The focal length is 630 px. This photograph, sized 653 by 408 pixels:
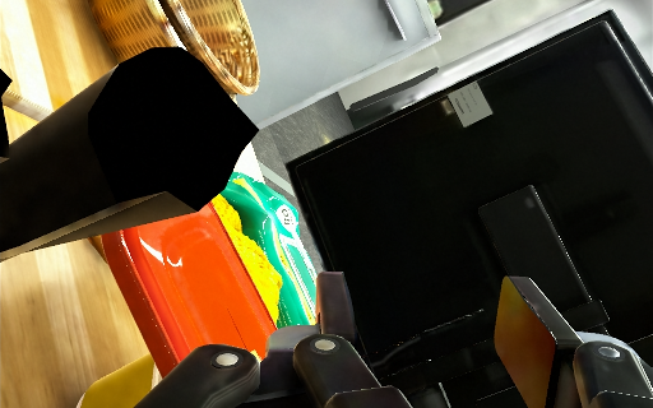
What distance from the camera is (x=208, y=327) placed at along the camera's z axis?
271mm

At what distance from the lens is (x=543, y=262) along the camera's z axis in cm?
139.6

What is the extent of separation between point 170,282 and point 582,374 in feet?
0.583

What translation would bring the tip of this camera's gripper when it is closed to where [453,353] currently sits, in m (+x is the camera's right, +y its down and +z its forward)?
(0.252, 0.300, 1.211)

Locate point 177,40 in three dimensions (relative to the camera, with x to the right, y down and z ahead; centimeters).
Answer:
(-11.1, -12.2, 47.0)

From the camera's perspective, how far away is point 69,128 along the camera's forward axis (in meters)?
0.017

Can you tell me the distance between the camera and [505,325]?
6.47 inches

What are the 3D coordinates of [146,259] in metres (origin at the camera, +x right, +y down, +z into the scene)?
(-0.071, 0.022, 0.248)

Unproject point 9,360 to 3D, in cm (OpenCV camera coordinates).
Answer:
(-13.8, 6.8, 27.5)

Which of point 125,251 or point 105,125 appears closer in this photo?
point 105,125

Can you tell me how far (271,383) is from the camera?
11.9 cm

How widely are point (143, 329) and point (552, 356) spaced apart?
0.528 ft

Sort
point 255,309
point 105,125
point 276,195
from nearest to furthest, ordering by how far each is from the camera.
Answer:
point 105,125 < point 255,309 < point 276,195

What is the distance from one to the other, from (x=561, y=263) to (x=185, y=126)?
146.7 centimetres

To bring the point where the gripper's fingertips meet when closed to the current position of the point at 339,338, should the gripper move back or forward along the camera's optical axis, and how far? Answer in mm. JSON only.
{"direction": "back", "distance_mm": 47}

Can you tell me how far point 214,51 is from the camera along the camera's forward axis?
1.986 feet

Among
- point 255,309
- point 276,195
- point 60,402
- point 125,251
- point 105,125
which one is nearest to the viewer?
point 105,125

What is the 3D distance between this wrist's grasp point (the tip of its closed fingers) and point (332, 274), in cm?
2.8

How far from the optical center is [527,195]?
56.49 inches

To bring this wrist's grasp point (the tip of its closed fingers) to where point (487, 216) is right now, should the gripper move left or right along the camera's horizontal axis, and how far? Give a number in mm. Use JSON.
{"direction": "right", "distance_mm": 345}

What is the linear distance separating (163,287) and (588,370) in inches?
6.88

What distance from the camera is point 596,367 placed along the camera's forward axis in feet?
0.387

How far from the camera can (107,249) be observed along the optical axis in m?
0.242

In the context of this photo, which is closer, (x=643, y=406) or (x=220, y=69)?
(x=643, y=406)

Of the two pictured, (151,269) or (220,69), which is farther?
(220,69)

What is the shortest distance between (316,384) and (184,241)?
0.190m

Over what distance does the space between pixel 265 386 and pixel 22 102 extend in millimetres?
318
